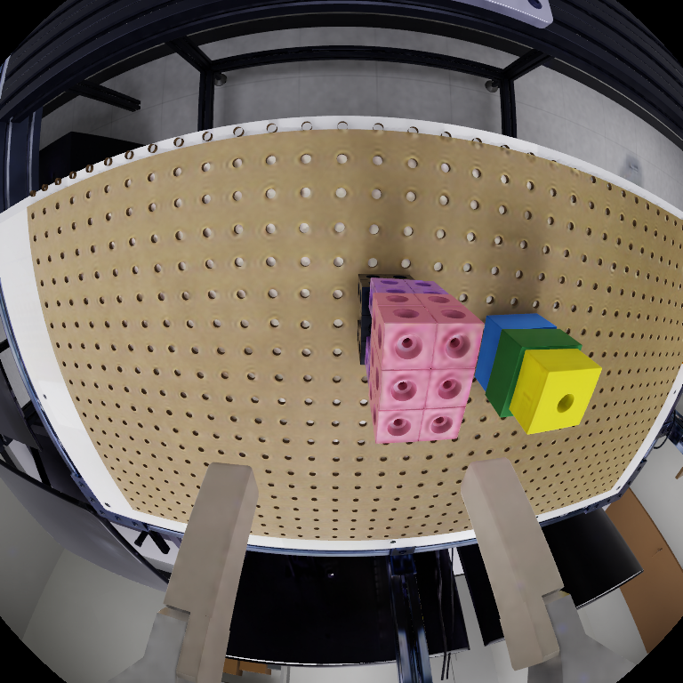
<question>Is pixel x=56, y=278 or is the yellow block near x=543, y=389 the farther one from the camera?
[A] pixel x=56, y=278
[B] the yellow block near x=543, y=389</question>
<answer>A</answer>
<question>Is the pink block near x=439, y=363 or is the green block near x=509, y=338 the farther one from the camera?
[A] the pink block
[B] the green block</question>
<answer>B</answer>
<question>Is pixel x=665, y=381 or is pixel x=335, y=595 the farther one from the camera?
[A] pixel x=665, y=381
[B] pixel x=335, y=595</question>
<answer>B</answer>
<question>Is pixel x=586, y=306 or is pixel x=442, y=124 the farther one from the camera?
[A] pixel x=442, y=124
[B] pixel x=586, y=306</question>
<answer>B</answer>
